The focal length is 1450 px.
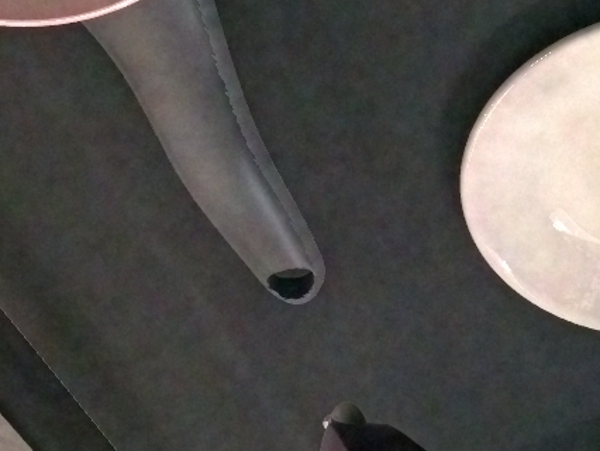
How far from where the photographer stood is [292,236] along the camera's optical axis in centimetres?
34.2

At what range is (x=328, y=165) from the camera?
37.6cm

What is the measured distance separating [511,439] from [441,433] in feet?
0.067

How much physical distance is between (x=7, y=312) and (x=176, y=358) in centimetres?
5.2

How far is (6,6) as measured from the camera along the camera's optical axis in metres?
0.319

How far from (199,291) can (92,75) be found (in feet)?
0.250

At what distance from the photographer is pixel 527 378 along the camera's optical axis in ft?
1.373

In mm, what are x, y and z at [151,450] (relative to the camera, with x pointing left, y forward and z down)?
(47, 456, 71)

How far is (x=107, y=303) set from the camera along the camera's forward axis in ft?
1.367

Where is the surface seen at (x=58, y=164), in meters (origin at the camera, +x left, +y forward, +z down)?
(0.065, 0.385, -0.016)

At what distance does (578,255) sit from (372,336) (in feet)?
0.213

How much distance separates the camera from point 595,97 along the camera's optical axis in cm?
35.1

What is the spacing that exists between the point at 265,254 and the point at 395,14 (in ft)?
0.211

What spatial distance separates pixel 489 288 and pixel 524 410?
0.049 m

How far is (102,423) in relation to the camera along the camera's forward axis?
0.449 metres

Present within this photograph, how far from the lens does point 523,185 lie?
14.46 inches

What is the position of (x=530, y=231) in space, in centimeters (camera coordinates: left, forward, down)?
(-5.8, 37.5, 0.2)

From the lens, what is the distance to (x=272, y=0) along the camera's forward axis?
0.346 meters
